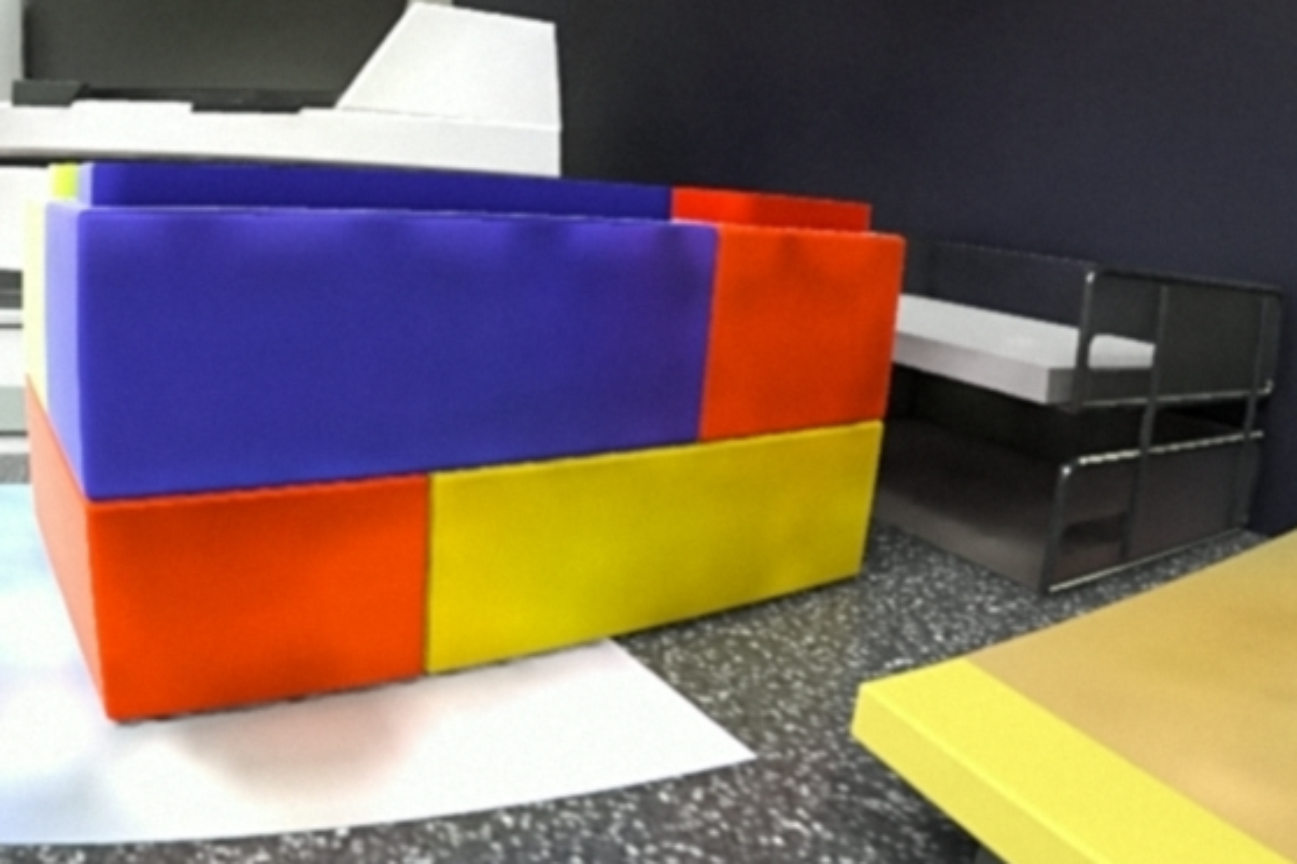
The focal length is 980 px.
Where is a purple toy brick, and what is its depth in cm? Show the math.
Position in the image: (296, 285)
Opposite edges: (381, 170), (381, 477)
Apparent span = 477 - 170 = 307 px
Physical span ≈ 8.1 cm
Depth = focal length * physical span / apparent span = 980 * 8.1 / 307 = 25.9 cm
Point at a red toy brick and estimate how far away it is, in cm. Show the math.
Position in the image: (806, 261)
Opposite edges: (785, 197), (812, 428)
Apparent span = sqrt((812 - 785)^2 + (428 - 197)^2) = 233 px
Physical span ≈ 8.3 cm
Depth = focal length * physical span / apparent span = 980 * 8.3 / 233 = 34.9 cm
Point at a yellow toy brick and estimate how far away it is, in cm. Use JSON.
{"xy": [634, 550], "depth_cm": 30.7}
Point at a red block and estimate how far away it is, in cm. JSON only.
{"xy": [136, 620], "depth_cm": 22.8}
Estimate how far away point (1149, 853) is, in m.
0.119
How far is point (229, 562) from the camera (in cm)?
23.9
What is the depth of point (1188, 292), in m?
0.364
